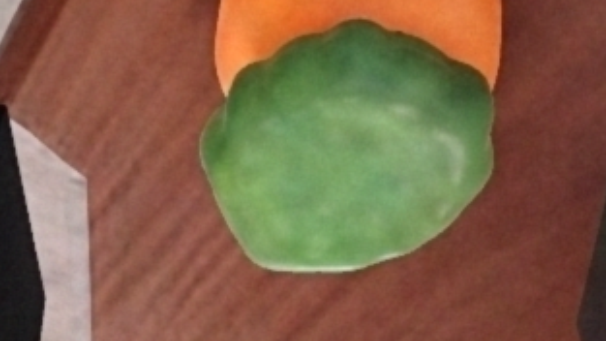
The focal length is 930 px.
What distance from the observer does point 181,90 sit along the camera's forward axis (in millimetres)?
142

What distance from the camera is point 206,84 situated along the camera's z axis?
141mm

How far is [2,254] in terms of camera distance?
0.238ft

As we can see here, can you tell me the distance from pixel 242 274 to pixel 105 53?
0.05 meters

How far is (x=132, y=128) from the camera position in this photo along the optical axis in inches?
5.78

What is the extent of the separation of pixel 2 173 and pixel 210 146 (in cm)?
3.1

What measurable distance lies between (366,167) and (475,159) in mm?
11

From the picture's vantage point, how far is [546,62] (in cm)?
13.2

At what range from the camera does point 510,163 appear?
14.3cm

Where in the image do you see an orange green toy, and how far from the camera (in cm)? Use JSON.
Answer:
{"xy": [405, 86], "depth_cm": 9.0}

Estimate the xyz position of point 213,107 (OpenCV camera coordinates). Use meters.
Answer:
(-0.014, -0.010, 0.143)

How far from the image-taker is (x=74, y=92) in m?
0.14

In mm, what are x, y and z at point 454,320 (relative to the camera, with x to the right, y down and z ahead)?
(27, 26, 163)

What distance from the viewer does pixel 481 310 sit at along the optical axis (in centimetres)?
16.1
